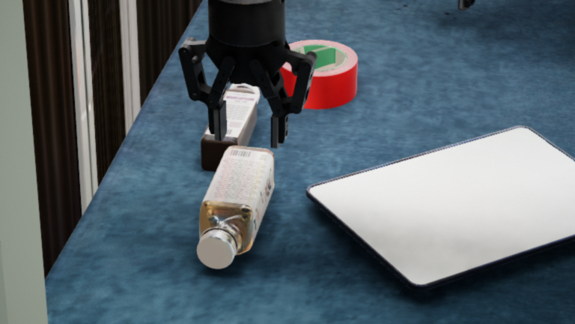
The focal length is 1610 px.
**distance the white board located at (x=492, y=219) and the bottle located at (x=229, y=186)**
0.9ft

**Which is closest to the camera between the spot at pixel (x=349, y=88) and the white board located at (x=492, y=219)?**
the white board located at (x=492, y=219)

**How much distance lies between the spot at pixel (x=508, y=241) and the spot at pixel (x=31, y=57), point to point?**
2.1ft

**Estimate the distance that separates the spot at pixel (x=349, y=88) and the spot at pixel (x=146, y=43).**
2.3ft

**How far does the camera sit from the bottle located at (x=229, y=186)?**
5.7ft

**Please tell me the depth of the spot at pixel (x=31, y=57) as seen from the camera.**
6.4ft

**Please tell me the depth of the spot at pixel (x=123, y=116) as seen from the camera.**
8.6ft

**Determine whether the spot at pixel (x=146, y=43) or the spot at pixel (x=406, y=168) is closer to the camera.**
the spot at pixel (x=406, y=168)

